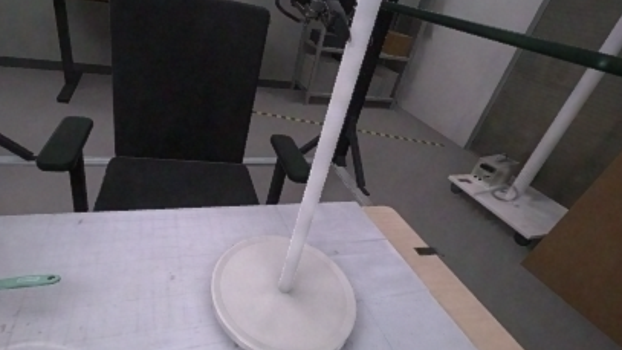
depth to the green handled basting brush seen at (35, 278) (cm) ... 35
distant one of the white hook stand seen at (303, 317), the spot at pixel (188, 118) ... spot at pixel (188, 118)
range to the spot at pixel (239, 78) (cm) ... 106
